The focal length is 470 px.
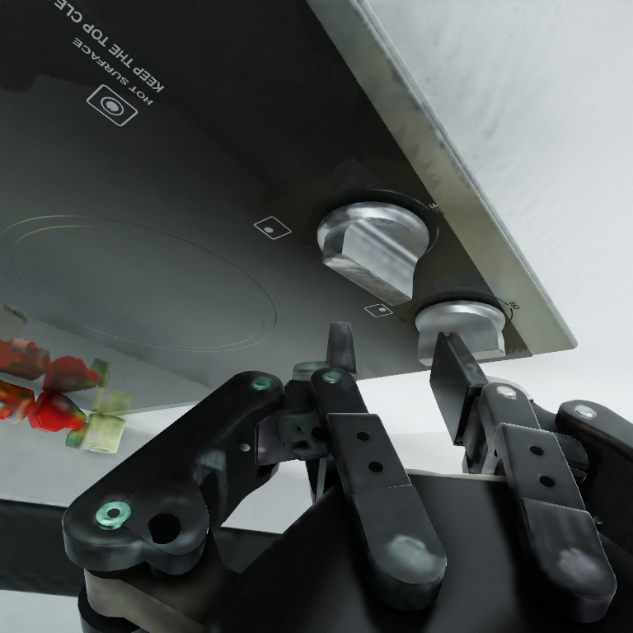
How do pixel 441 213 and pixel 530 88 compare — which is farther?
pixel 441 213

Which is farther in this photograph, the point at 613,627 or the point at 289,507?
the point at 289,507

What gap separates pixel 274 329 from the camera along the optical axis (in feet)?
0.89

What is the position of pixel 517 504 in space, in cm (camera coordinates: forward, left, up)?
(8.4, -3.6, -3.3)

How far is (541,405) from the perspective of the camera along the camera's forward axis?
35.2 centimetres

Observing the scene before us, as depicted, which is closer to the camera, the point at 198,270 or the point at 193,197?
the point at 193,197

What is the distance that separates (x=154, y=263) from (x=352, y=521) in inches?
6.73

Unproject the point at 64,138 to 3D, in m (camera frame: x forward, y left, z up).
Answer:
(0.153, 0.081, 0.058)

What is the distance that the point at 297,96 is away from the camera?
12.9 centimetres

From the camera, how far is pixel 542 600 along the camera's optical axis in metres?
0.07

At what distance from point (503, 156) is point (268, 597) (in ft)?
0.44

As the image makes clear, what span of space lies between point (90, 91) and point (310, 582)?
0.14m

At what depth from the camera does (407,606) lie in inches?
2.64

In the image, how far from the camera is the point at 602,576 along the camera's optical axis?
0.229 ft

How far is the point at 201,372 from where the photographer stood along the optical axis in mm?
358

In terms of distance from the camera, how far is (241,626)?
65 mm

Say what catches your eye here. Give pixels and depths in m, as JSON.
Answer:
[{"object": "hob knob", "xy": [394, 250], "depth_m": 0.173}]

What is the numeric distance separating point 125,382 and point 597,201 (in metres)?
0.37
